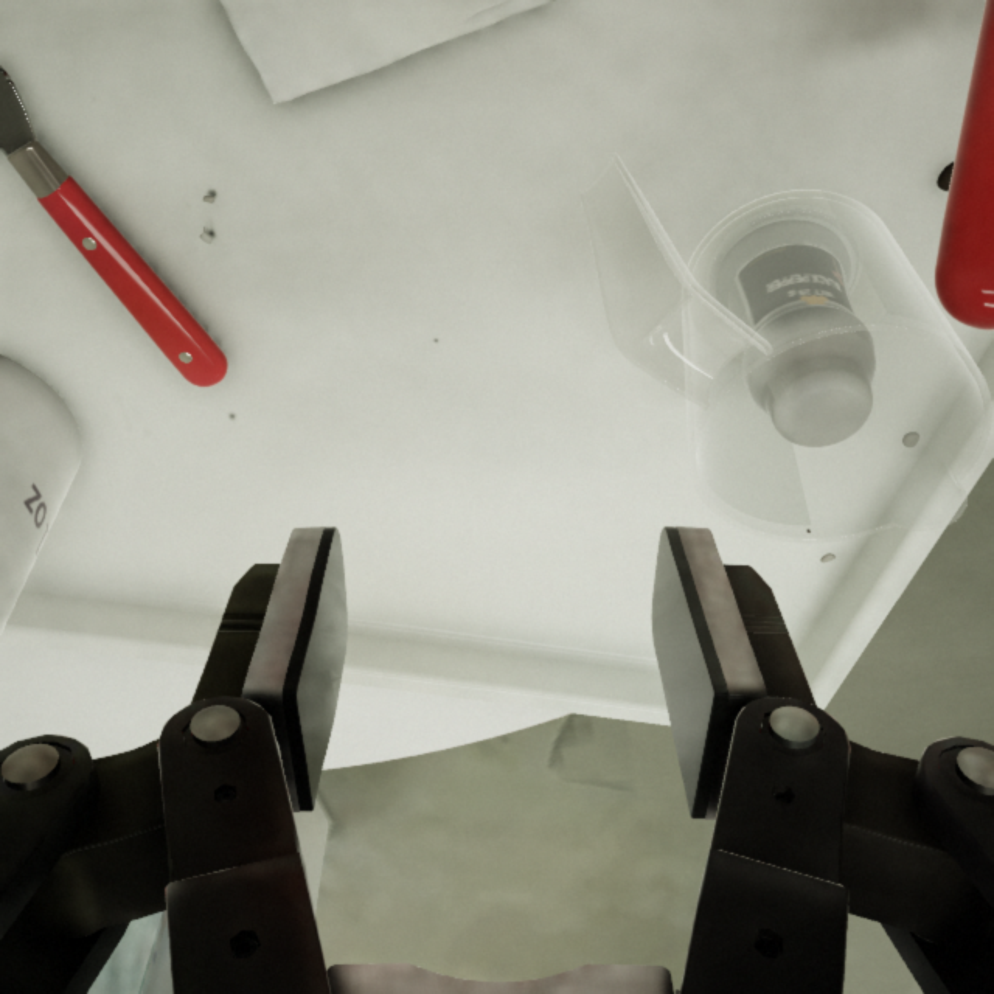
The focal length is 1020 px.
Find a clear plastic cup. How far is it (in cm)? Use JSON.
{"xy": [820, 255], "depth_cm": 28.3}
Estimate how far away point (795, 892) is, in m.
0.088
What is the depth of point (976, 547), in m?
1.490
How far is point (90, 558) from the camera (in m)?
0.456
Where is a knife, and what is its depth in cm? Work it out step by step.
Location: (107, 247)
Endpoints: (77, 249), (111, 222)
Span in the image = √((111 − 77)² + (249 − 222)²) = 43 px
Physical span ≈ 1.4 cm
Depth = focal length × physical span ÷ span in the image = 1020 × 1.4 ÷ 43 = 33.2 cm
